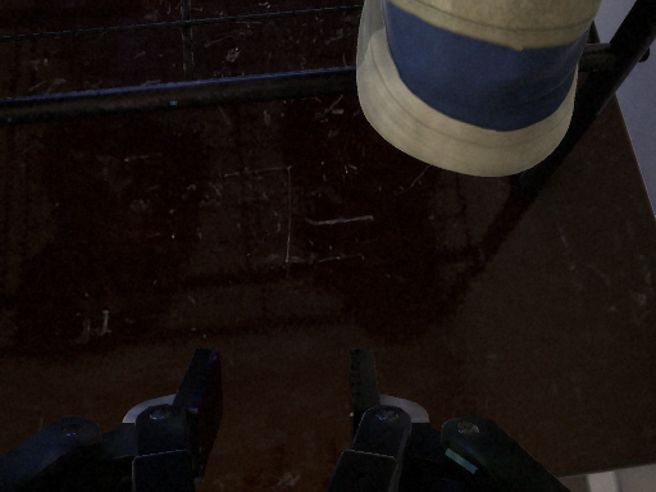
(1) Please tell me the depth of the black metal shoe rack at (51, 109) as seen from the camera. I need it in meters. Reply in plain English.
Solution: From the lens, the black metal shoe rack at (51, 109) is about 0.297 m away.
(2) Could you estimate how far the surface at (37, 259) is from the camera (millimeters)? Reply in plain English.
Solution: The surface at (37, 259) appears at a camera distance of 424 mm.
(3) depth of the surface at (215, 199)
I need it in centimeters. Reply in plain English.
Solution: In camera coordinates, the surface at (215, 199) has a depth of 43.9 cm.
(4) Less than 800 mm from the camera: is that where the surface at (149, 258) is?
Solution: yes
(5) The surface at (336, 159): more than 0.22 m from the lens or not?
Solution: yes
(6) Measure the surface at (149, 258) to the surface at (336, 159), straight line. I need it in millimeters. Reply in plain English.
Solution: The actual distance between the surface at (149, 258) and the surface at (336, 159) is close to 137 mm.
